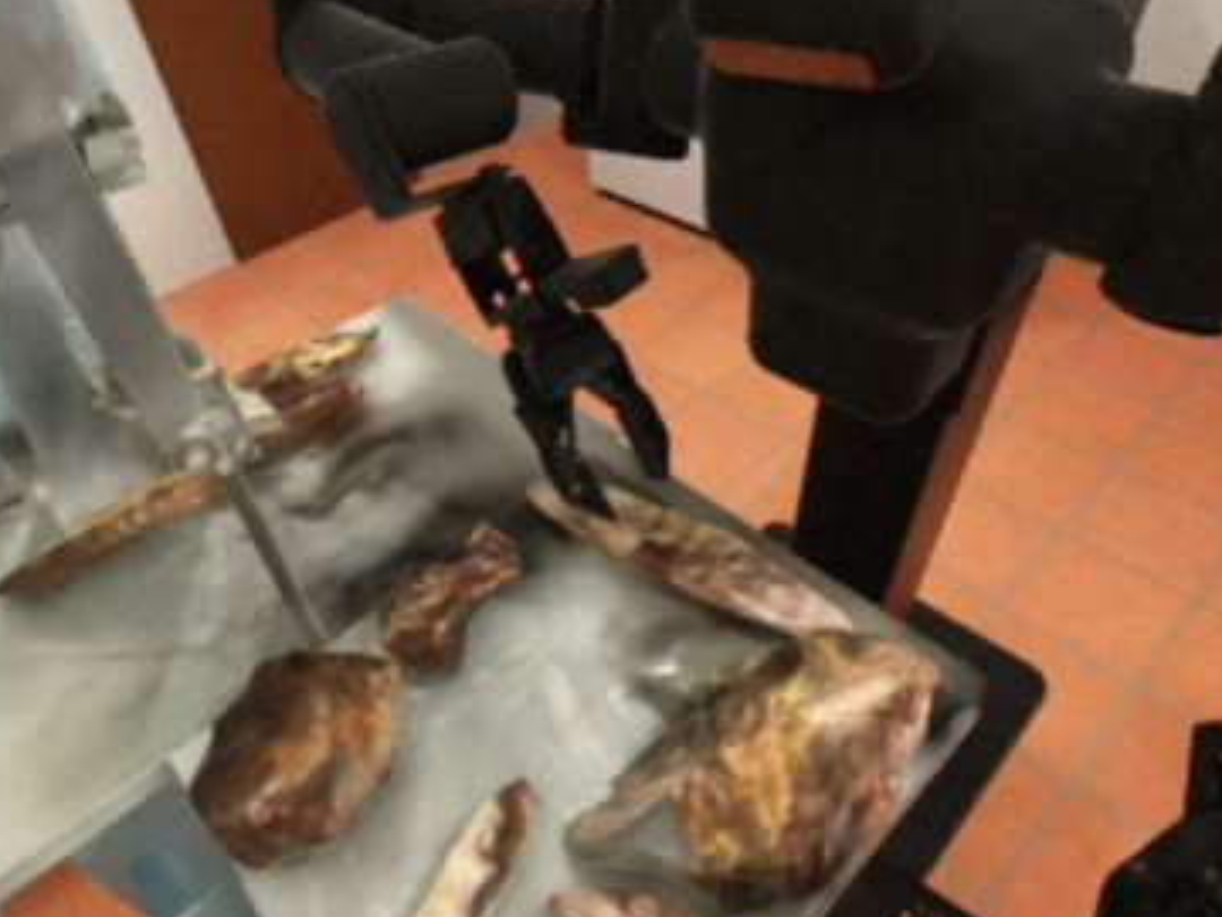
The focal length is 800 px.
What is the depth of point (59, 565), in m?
0.757
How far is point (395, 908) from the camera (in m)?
0.534
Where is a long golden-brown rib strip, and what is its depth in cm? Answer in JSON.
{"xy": [123, 524], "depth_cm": 77.8}
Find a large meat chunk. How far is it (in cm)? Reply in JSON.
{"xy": [860, 708], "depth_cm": 52.2}
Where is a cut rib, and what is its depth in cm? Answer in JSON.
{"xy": [697, 558], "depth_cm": 67.7}
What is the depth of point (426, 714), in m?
0.632
